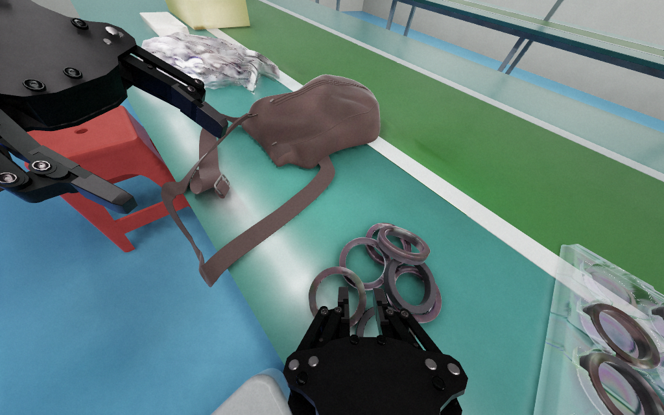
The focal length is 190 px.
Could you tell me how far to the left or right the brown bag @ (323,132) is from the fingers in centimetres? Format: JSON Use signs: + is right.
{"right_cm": -5.0}
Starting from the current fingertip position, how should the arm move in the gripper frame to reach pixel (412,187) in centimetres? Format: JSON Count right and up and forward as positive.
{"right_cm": 9.4, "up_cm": 6.7, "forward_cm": 17.3}
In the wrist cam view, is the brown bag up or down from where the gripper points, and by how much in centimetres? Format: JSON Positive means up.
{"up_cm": 15.1}
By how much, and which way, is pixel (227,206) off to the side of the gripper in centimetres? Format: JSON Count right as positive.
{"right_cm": -16.9}
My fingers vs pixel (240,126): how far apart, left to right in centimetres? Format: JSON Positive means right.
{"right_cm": -21.1}
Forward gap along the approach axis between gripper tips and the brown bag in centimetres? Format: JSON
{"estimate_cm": 18.0}
